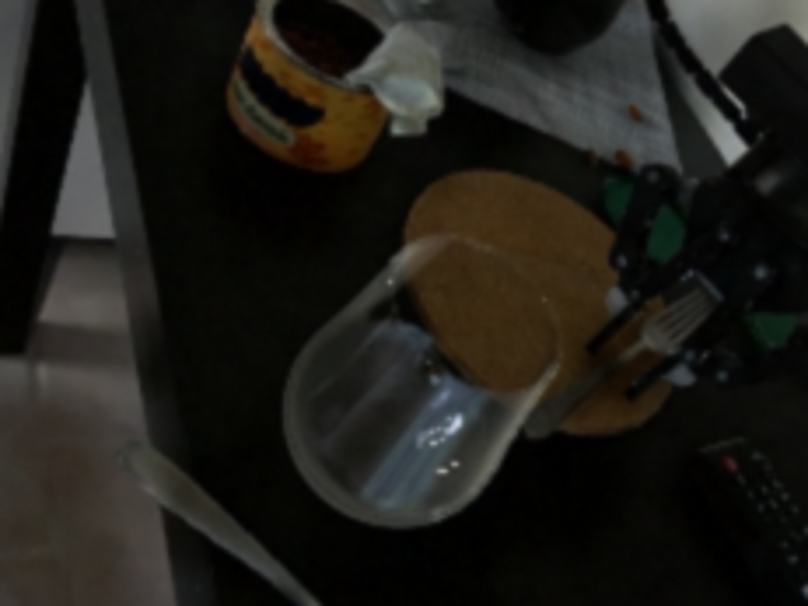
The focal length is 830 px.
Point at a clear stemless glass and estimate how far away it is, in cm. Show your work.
Pixel: (365, 422)
Endpoints: (316, 493), (531, 278)
Size in the image = √((531 − 316)² + (493 − 278)²) = 304 px
True size ≈ 11.2 cm
Depth = focal length × true size / size in the image = 830 × 11.2 / 304 = 30.6 cm
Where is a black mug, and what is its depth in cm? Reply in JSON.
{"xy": [536, 1], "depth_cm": 62.1}
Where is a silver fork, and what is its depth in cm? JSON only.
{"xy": [547, 411], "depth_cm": 41.5}
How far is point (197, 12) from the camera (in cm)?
48.4
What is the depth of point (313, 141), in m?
0.43
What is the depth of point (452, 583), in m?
0.34
